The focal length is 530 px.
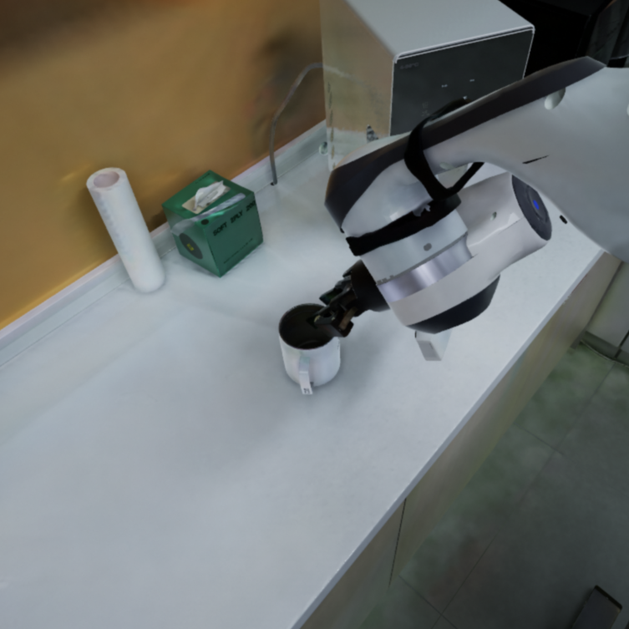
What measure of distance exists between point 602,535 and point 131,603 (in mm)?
1304

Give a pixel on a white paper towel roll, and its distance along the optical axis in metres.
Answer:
(139, 244), 0.842 metres

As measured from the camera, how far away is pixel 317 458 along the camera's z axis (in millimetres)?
702

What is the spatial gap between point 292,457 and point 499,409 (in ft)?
1.851

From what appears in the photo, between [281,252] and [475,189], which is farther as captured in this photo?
[281,252]

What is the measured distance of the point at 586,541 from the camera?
1.409 m

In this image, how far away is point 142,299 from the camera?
35.69 inches

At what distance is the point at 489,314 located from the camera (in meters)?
0.838

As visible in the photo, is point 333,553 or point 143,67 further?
point 143,67

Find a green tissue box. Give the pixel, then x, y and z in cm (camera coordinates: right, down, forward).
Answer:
[238,230], at (-13.1, -14.6, 90.6)

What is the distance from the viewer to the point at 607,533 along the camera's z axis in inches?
55.88

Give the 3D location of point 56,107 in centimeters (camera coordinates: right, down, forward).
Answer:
(-35.7, -28.7, 72.5)

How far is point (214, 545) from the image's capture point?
2.097 ft

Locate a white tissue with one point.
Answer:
(201,198)

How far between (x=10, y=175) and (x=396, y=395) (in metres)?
0.621

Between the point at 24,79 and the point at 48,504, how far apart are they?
0.552 m

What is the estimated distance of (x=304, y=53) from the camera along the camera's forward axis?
1.018m

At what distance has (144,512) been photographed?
0.670 m

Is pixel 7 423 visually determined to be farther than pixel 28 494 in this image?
Yes

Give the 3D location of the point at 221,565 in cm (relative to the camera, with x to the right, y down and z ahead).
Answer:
(-11.0, 29.8, 62.5)

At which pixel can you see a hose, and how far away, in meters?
(295, 83), 0.945 meters
